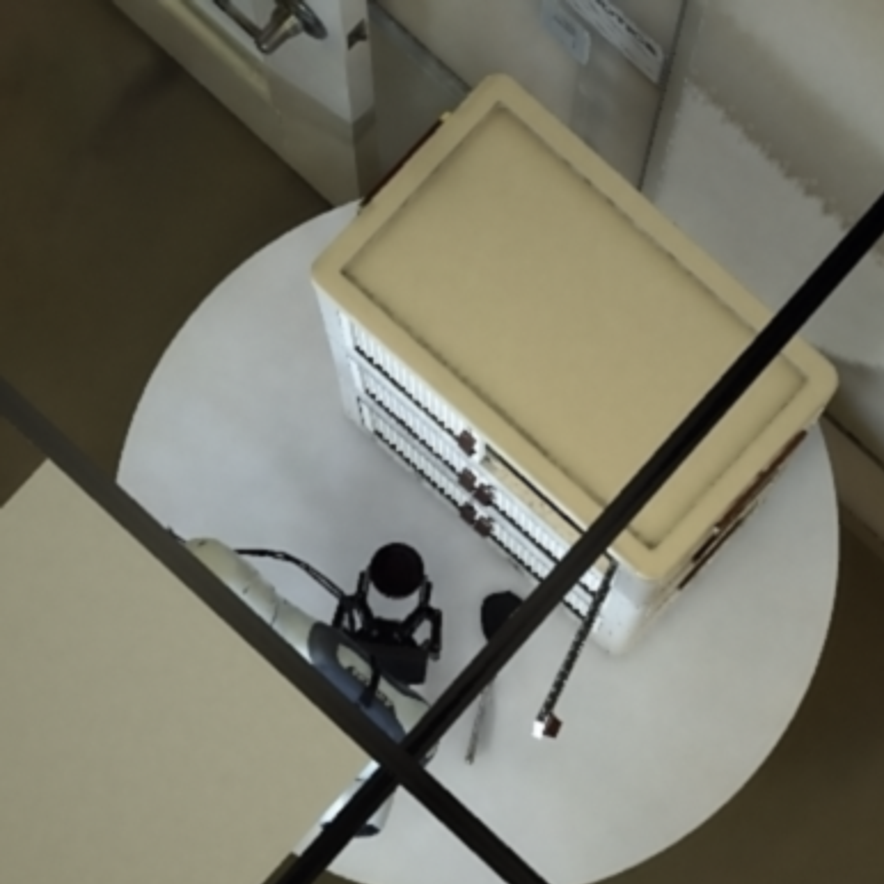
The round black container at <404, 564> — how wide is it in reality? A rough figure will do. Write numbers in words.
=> seven centimetres
